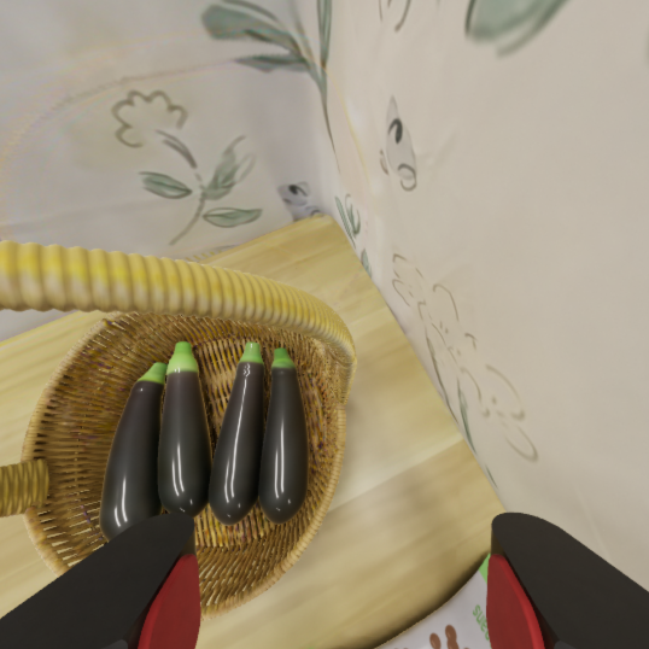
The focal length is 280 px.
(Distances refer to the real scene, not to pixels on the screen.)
The point at (185, 582) and the point at (159, 601) sit about 13 millimetres from each other.
The distance between the lens and the dark eggplant at (237, 487) is 227 millimetres.
The estimated depth of the point at (263, 258) from the camera is 381 millimetres.
The z-distance from the camera to the point at (159, 601) is 71 millimetres.
